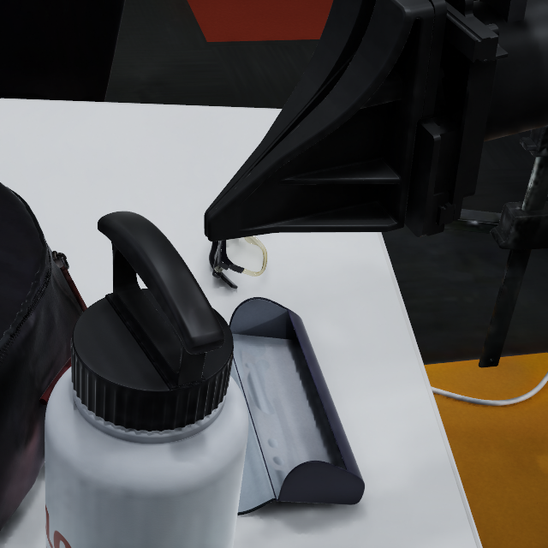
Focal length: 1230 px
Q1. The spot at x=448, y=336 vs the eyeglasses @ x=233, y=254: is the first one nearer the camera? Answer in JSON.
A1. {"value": false}

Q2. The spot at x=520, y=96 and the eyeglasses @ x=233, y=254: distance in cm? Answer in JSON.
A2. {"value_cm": 48}

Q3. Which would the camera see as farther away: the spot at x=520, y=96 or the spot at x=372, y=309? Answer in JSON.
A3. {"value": "spot at x=372, y=309"}

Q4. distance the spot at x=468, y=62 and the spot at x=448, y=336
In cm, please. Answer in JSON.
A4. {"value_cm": 168}

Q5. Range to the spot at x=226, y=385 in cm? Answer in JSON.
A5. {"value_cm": 53}

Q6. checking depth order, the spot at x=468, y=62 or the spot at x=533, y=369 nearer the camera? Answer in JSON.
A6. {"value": "spot at x=468, y=62"}

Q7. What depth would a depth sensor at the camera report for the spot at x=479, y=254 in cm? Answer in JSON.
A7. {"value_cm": 234}

